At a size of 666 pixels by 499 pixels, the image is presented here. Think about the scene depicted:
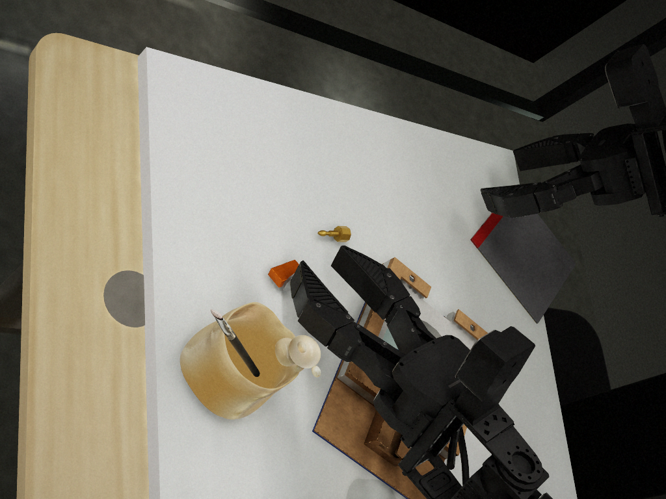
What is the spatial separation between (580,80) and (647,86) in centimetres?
138.4

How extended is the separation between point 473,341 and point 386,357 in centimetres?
21.2

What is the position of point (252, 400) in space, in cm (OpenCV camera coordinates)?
(-6.6, 12.3, 77.7)

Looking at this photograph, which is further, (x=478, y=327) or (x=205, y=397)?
(x=478, y=327)

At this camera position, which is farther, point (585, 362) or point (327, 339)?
point (585, 362)

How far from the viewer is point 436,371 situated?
794mm

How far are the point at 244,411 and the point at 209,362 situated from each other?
0.189 ft

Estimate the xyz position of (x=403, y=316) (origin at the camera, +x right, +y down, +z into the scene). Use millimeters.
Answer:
(63, 59, 849)

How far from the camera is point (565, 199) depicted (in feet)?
3.293

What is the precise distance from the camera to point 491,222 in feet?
3.656

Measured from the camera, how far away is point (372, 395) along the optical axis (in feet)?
2.935

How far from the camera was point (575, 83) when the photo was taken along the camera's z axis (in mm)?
2275

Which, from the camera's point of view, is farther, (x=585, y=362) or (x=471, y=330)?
(x=585, y=362)

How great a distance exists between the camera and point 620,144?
987 millimetres

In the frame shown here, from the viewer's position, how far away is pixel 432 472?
82.6 centimetres

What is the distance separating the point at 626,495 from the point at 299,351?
69.2cm

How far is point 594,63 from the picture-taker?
223.7cm
